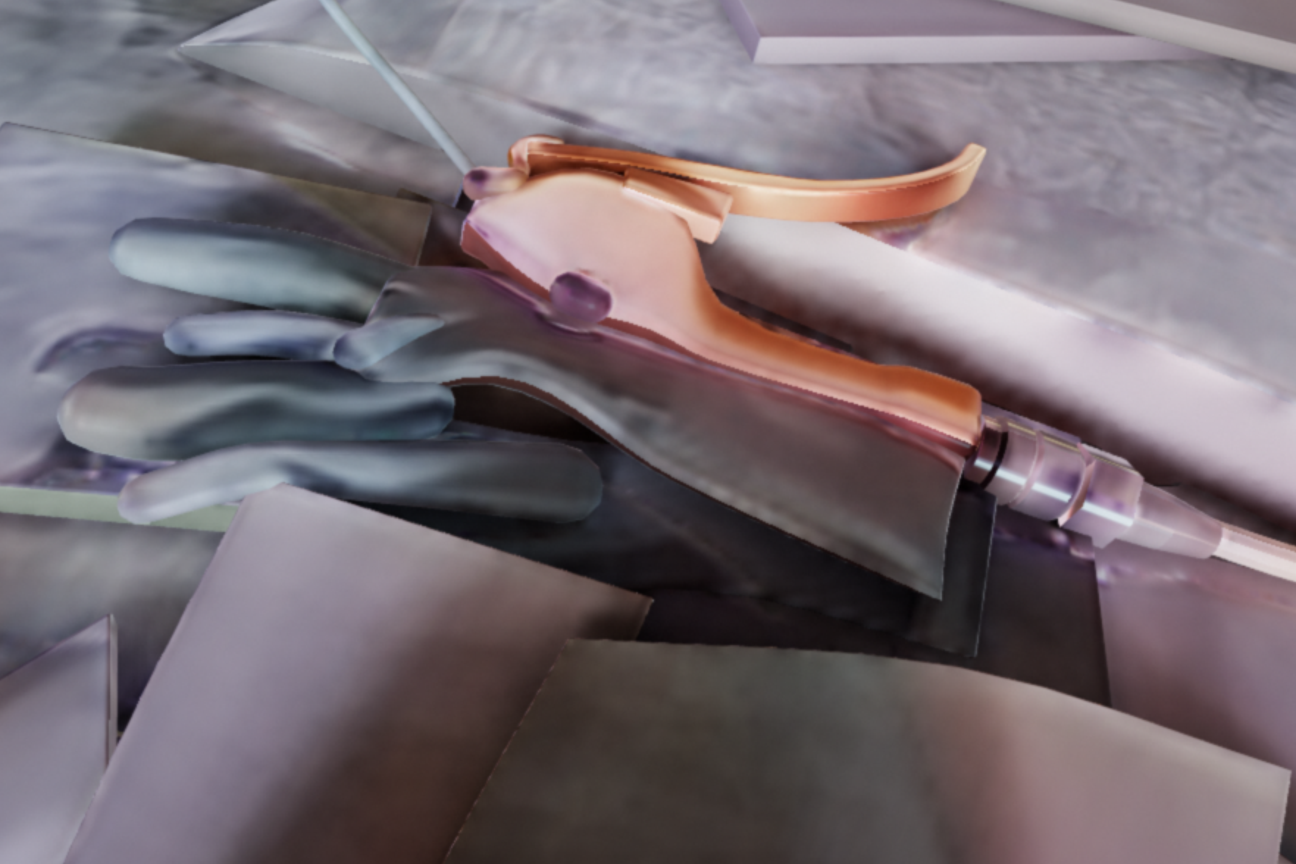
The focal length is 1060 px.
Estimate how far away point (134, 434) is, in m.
0.212
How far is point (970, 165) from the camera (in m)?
0.279
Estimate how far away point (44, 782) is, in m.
0.188
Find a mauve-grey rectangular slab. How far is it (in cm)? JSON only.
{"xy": [775, 12], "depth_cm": 31.9}
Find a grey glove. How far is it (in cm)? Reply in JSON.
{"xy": [803, 478], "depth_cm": 23.3}
